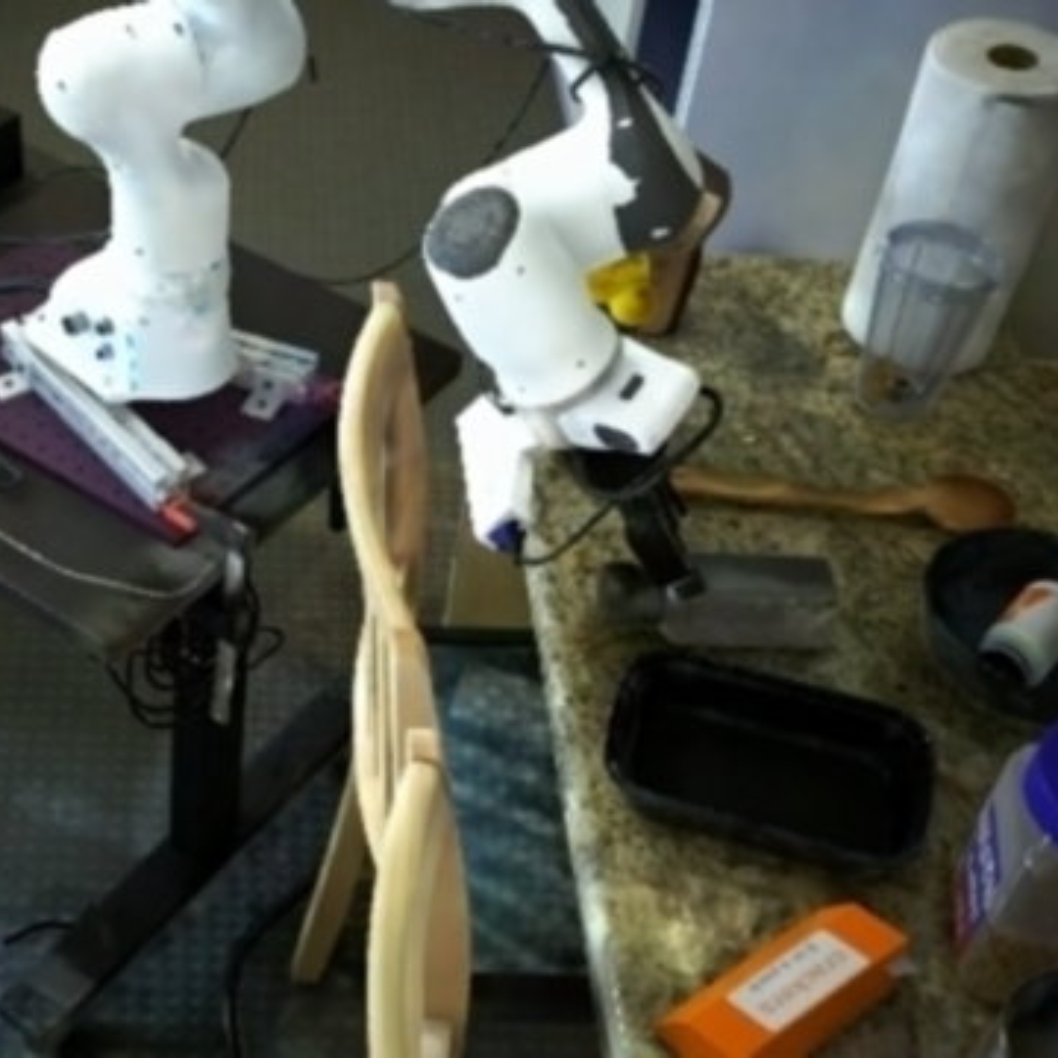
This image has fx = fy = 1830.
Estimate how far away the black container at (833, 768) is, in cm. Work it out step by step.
Physical span: about 22.6 cm
Opposite edges: (608, 720), (937, 810)
Apparent span = sqrt((937 - 608)^2 + (810 - 720)^2) = 341 px
Depth = focal length * physical span / apparent span = 1830 * 22.6 / 341 = 121.3 cm
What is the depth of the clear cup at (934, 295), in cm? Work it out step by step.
Physical span: about 17.3 cm
Opposite edges: (915, 422), (946, 223)
Apparent span = sqrt((946 - 915)^2 + (422 - 223)^2) = 201 px
Depth = focal length * physical span / apparent span = 1830 * 17.3 / 201 = 157.5 cm
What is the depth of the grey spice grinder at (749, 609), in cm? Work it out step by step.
Physical span: about 7.1 cm
Opposite edges: (748, 646), (752, 553)
Apparent span = sqrt((752 - 748)^2 + (646 - 553)^2) = 93 px
Depth = focal length * physical span / apparent span = 1830 * 7.1 / 93 = 139.7 cm
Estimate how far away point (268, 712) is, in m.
2.621
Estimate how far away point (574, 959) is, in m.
1.598
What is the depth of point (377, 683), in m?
1.477
